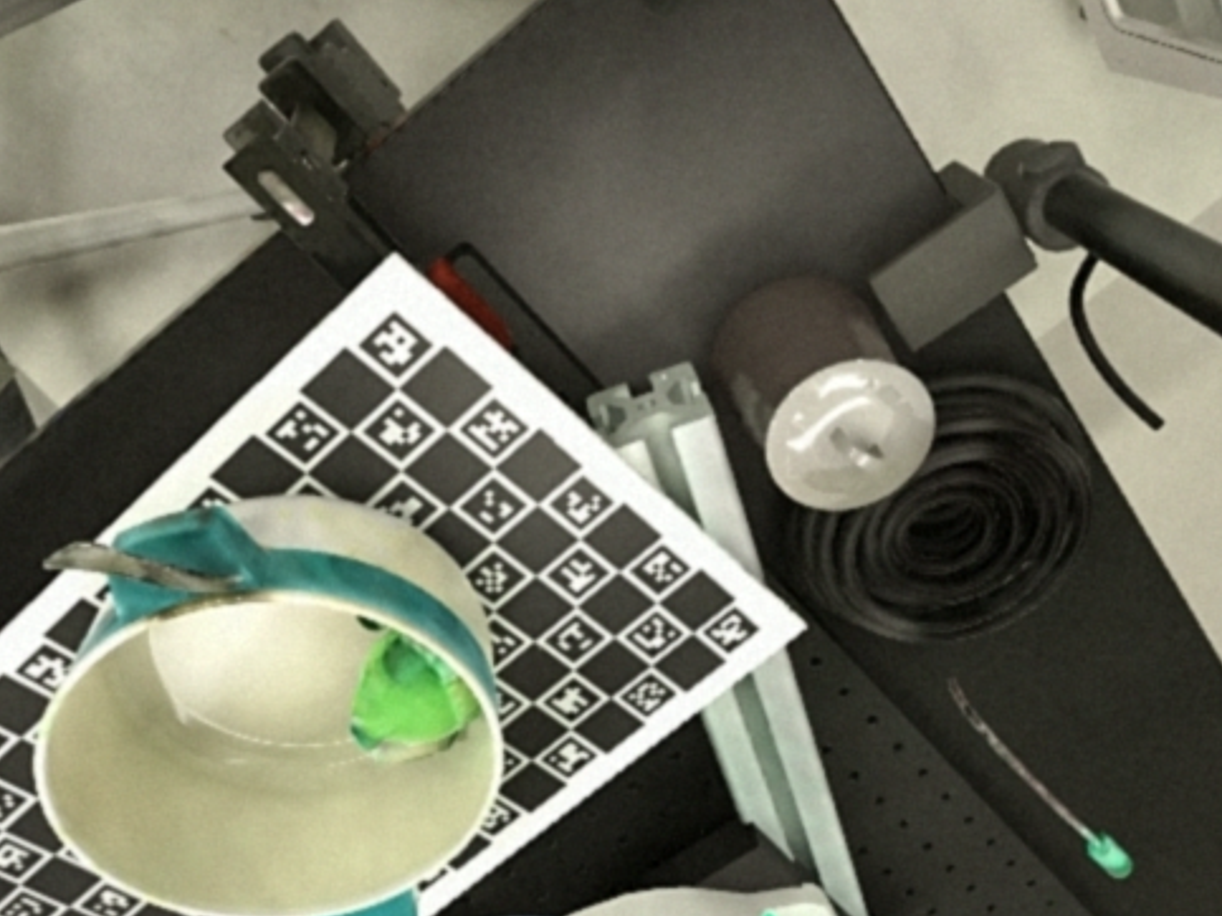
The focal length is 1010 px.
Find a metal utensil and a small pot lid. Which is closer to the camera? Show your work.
Metal utensil: at (87, 550), depth ~ 22.1 cm
Small pot lid: at (856, 456), depth ~ 30.7 cm
Comparison: 22.1 < 30.7
Answer: metal utensil
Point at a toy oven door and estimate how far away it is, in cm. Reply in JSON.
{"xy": [1180, 18], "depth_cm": 92.3}
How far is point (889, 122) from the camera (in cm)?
34.6
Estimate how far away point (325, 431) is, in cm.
30.2
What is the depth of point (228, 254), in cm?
110.1
